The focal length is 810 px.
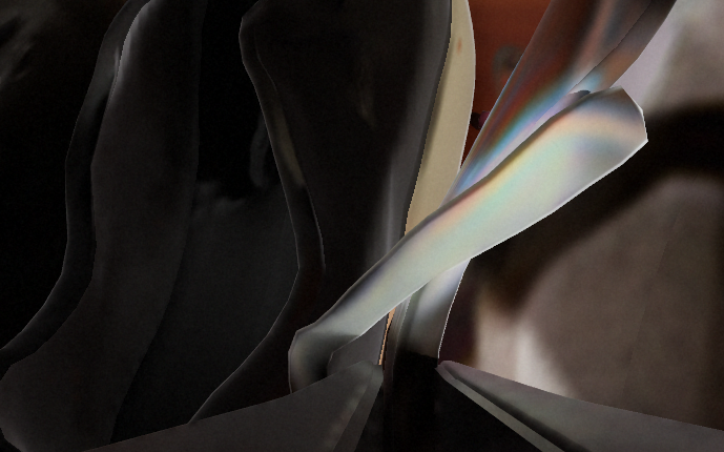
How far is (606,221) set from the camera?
4.01 inches

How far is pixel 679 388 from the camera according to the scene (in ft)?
0.30

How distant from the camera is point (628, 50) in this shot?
0.255 feet

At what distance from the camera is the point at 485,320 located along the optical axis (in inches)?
4.02

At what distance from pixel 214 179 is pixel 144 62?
0.147 ft

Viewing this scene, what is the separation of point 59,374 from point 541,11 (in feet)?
0.73

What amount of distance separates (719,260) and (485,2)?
24.6cm

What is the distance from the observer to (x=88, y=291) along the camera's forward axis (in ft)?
0.65

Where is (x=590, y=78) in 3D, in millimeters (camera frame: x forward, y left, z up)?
(77, -22, 14)

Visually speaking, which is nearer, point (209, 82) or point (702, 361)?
point (702, 361)

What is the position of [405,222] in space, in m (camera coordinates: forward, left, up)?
(0.243, -0.013, 0.001)

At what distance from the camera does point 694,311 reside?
0.10m

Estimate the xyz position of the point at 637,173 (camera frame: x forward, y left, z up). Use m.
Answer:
(0.103, -0.035, 0.007)

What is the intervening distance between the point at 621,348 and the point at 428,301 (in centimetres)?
2.8

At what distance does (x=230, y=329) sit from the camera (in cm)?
23.4

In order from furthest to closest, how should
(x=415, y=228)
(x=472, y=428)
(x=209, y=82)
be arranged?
(x=209, y=82) → (x=415, y=228) → (x=472, y=428)

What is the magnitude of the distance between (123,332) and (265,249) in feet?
0.16

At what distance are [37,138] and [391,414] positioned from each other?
190 millimetres

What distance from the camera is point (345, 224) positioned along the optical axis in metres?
0.20

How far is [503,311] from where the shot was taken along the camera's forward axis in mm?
102

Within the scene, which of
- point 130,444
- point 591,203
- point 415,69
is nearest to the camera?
point 130,444

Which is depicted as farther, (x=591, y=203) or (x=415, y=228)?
(x=591, y=203)

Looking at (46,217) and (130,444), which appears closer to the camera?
(130,444)
